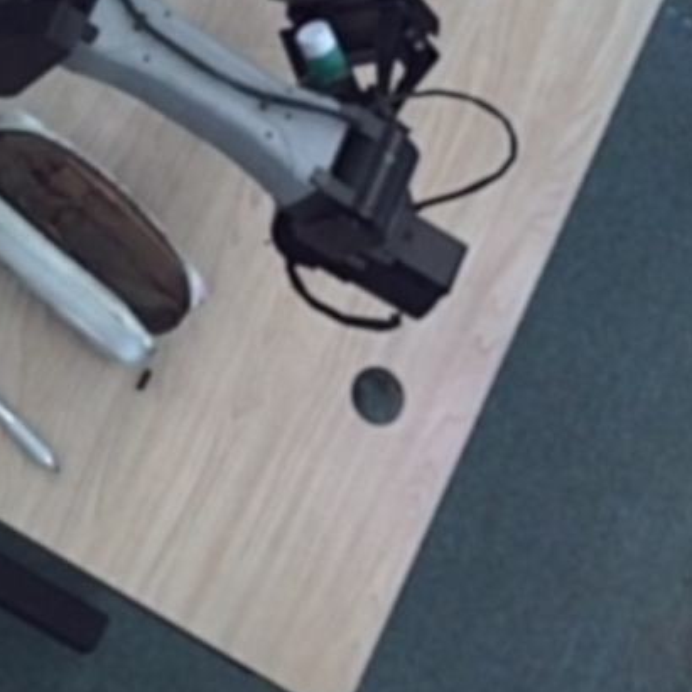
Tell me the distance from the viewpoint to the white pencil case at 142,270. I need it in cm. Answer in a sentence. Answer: The depth is 198 cm.
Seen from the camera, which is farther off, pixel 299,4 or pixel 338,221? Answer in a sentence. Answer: Pixel 299,4 is deeper.
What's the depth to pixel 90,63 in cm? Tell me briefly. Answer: Estimated at 161 cm.
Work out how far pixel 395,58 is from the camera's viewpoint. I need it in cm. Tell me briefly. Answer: Roughly 191 cm from the viewpoint.
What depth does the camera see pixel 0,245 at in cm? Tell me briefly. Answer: Roughly 189 cm.
